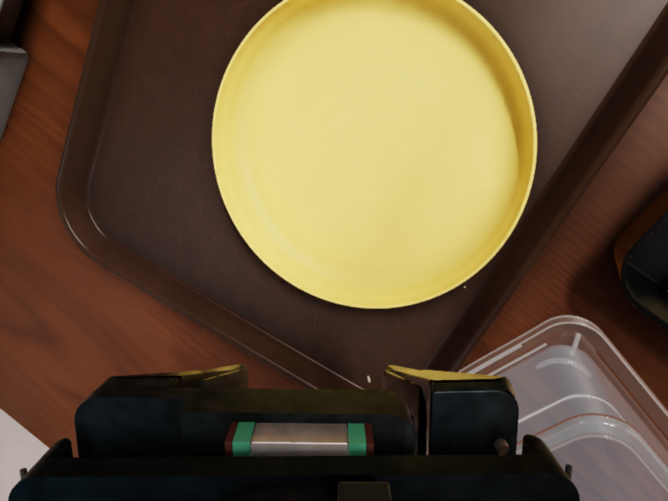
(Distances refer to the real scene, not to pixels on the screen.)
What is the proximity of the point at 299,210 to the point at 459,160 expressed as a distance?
0.104 m

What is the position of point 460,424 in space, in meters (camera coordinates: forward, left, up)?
(0.121, -0.029, -0.040)

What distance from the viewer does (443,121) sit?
29.6cm

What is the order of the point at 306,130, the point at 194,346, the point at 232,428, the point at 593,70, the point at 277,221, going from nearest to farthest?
the point at 232,428
the point at 593,70
the point at 306,130
the point at 277,221
the point at 194,346

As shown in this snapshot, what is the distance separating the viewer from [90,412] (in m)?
0.116

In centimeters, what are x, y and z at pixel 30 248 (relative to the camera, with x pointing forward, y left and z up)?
(41.7, 24.1, 0.2)

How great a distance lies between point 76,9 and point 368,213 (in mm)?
234

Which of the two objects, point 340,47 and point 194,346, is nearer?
point 340,47

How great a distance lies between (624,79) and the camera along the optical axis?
267mm

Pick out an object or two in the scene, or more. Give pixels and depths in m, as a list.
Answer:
- yellow plate (348, 203): 0.326 m

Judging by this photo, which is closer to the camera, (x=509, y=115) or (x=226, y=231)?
(x=509, y=115)

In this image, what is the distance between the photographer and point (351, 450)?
0.103 meters

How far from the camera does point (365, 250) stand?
0.332 meters

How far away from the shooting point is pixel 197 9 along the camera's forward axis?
0.319 m

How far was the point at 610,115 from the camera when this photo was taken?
27.0 cm

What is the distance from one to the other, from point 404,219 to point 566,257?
0.097m

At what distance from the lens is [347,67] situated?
301 millimetres

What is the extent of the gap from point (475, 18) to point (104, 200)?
27.5cm
